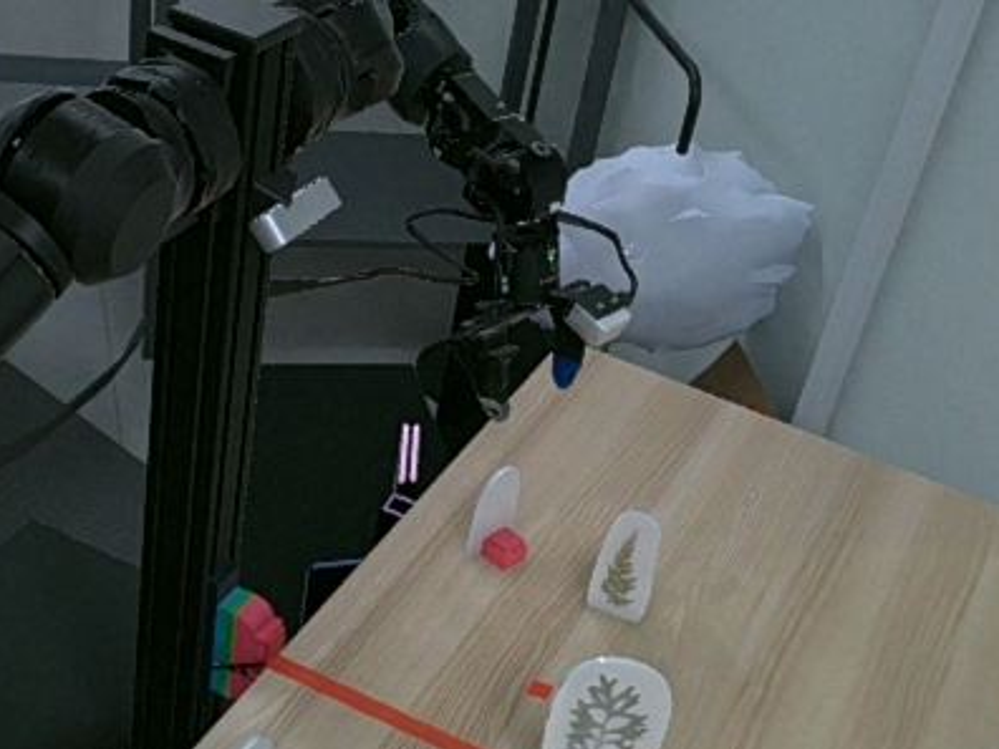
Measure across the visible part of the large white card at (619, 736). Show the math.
Physical size ≈ 9.7 cm
Edge pixels: (547, 719), (660, 747)
Size in pixels = √((660 - 547)² + (747 - 719)²) = 116 px
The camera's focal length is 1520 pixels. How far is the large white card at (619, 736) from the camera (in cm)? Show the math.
Depth = focal length × physical size / size in pixels = 1520 × 9.7 / 116 = 127.1 cm
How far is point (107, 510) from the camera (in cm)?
256.0
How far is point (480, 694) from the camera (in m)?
1.31
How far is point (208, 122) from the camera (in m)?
0.96
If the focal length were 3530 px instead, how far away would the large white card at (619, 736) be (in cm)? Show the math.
Depth = focal length × physical size / size in pixels = 3530 × 9.7 / 116 = 295.2 cm
